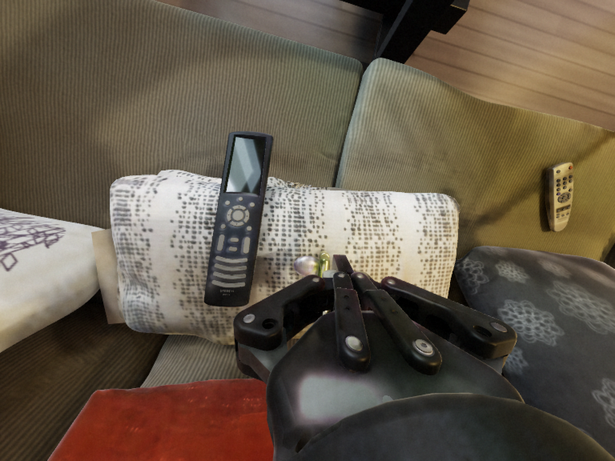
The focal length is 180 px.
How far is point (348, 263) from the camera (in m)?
0.143
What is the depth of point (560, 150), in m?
0.414
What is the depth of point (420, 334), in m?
0.070
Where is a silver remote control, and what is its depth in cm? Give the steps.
Location: (556, 198)
Endpoints: (559, 163), (559, 231)
Span in pixels = 231 − 163 = 68 px
Physical span ≈ 16.9 cm
Depth = focal length × physical span ÷ span in pixels = 180 × 16.9 ÷ 68 = 44.7 cm
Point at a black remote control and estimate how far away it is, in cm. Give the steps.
Location: (245, 154)
Endpoints: (226, 307), (251, 131)
Span in pixels = √((251 − 226)² + (307 − 131)²) = 178 px
Physical span ≈ 23.1 cm
Depth = focal length × physical span ÷ span in pixels = 180 × 23.1 ÷ 178 = 23.4 cm
